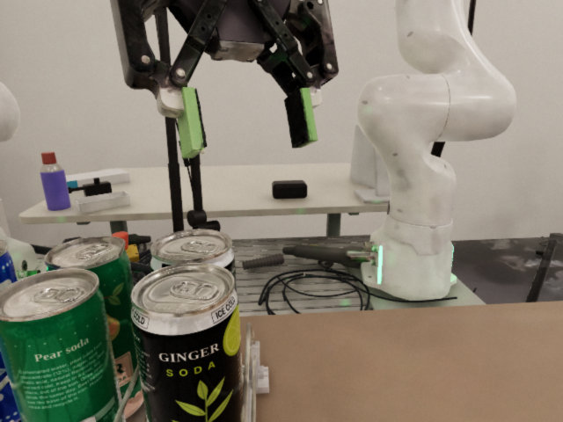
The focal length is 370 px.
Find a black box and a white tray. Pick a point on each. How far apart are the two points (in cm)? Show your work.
Black box: at (298, 186), depth ≈ 103.1 cm
White tray: at (123, 200), depth ≈ 98.0 cm
Offset in the image plane ≈ 47.4 cm
Depth offset = 103.1 - 98.0 = 5.1 cm
Distance = sqrt(offset in the image plane^2 + depth offset^2) = sqrt(47.4^2 + 5.1^2) = 47.7 cm
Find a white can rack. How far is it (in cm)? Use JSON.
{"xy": [258, 385], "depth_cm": 30.9}
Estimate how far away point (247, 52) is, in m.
0.237
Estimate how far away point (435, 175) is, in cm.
60.2
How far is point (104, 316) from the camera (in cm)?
21.1
